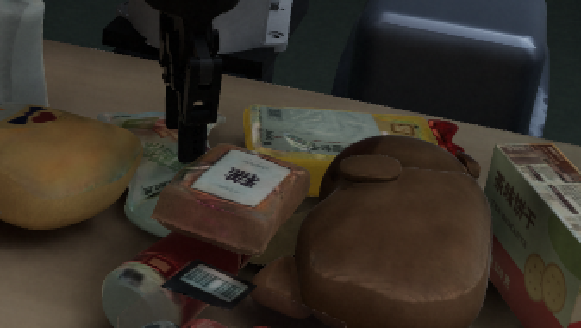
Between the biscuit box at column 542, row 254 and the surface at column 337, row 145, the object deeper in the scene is the surface at column 337, row 145.
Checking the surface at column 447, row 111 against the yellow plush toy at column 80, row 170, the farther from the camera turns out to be the surface at column 447, row 111.
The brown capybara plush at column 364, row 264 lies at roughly 0.77 metres from the camera.
